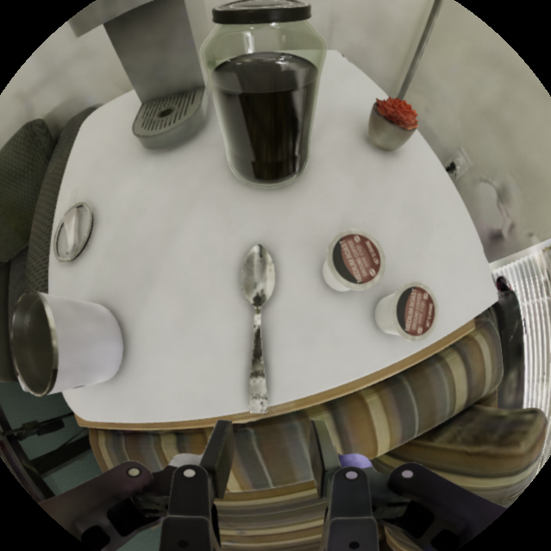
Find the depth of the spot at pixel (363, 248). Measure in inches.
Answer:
6.6in
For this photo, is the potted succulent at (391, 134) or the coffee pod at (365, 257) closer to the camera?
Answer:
The coffee pod
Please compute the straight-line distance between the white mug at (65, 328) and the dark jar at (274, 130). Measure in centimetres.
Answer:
22.4cm
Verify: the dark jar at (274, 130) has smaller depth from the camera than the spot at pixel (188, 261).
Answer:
Yep
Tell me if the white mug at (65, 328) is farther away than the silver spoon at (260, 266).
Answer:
Nope
